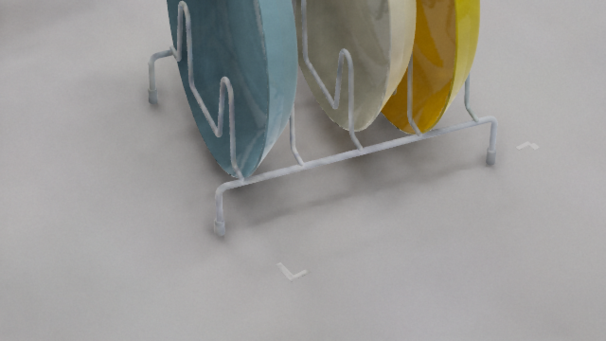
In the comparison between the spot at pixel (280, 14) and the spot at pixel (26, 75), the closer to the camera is the spot at pixel (280, 14).
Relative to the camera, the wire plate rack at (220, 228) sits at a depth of 1.22 m.
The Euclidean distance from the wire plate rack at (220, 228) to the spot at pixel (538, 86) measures 0.27 m.
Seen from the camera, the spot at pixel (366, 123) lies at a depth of 1.22 m.
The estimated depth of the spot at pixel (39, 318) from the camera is 1.17 m.
